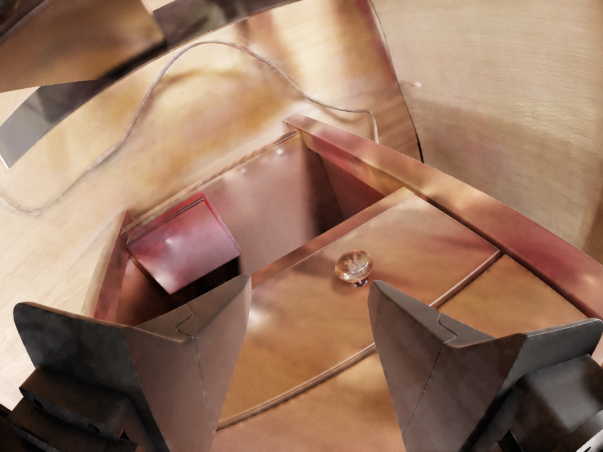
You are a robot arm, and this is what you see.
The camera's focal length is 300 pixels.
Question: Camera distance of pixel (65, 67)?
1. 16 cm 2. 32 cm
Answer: 1

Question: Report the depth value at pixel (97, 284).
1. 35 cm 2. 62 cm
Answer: 1

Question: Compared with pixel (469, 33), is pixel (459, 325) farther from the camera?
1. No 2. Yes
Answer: 1

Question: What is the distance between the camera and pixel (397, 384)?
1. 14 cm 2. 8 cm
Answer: 2

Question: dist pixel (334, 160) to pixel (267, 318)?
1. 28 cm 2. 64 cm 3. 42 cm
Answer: 1

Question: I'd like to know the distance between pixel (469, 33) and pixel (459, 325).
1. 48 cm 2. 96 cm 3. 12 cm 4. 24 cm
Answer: 1

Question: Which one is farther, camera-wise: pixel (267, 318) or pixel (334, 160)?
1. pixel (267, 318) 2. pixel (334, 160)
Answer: 2

